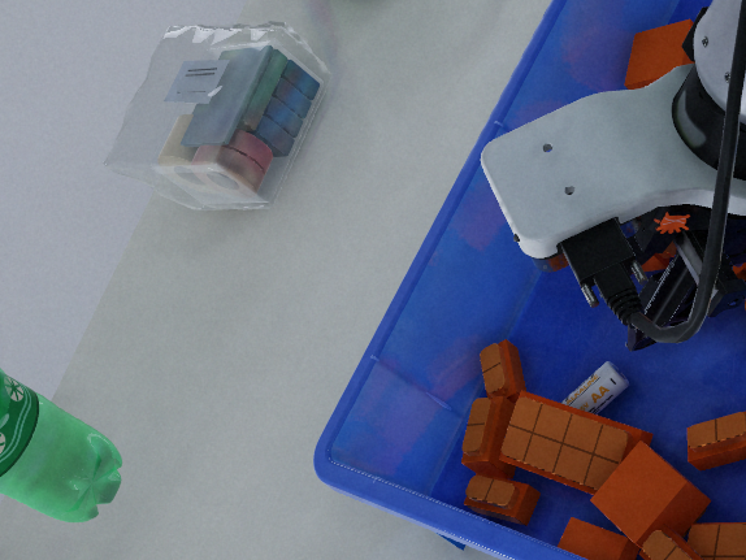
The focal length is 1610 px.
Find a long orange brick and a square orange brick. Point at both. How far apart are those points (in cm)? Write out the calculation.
Long orange brick: pixel (541, 435), depth ≈ 68.4 cm
Square orange brick: pixel (628, 506), depth ≈ 63.5 cm
Difference in the image plane ≈ 3.7 cm
Depth difference = 68.4 - 63.5 = 4.9 cm
Total distance = √(difference in the image plane² + depth difference²) = √(3.7² + 4.9²) = 6.1 cm
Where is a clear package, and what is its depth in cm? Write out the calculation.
Location: (233, 142)
Opposite edges: (178, 203), (261, 20)
Apparent size = √((261 - 178)² + (203 - 20)²) = 201 px
True size ≈ 12.4 cm
Depth = focal length · true size / apparent size = 1610 · 12.4 / 201 = 99.3 cm
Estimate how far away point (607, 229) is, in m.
0.56
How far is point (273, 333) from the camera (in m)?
0.90
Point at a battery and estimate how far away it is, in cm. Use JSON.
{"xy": [603, 389], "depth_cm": 69.2}
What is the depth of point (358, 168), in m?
0.92
